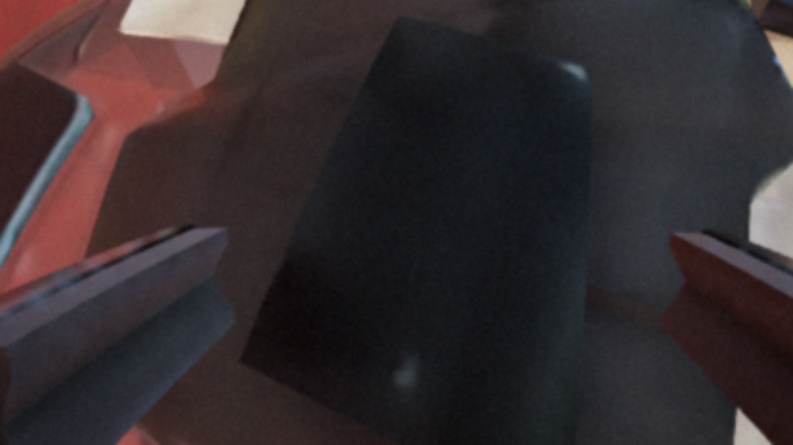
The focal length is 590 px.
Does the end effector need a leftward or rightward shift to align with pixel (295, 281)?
left

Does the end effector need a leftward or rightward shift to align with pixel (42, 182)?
left

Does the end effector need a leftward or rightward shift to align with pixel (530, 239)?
right

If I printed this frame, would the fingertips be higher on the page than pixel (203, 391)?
yes

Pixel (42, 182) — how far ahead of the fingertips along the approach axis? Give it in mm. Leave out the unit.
83

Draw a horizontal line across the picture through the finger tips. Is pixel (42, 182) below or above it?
above

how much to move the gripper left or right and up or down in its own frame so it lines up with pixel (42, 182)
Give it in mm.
left: 171 and up: 18

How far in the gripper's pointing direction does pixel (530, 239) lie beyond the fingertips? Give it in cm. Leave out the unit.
0.8

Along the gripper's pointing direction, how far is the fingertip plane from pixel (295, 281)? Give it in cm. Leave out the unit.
0.6

